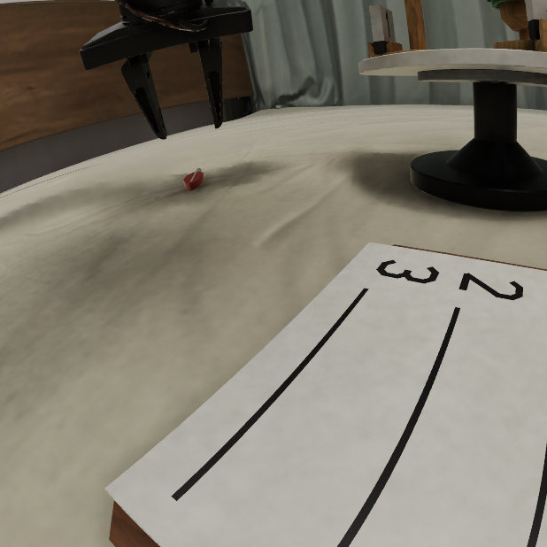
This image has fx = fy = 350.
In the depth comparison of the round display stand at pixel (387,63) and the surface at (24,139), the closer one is the round display stand at pixel (387,63).
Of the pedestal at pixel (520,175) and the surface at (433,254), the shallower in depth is the surface at (433,254).
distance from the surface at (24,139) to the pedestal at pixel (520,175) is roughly 93.9 cm
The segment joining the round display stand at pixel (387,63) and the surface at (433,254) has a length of 10.1 cm.
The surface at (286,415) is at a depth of 6.4 cm.
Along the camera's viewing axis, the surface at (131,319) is 11.8 cm out.
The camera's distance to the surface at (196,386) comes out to 8.7 cm.
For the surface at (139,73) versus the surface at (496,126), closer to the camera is the surface at (496,126).
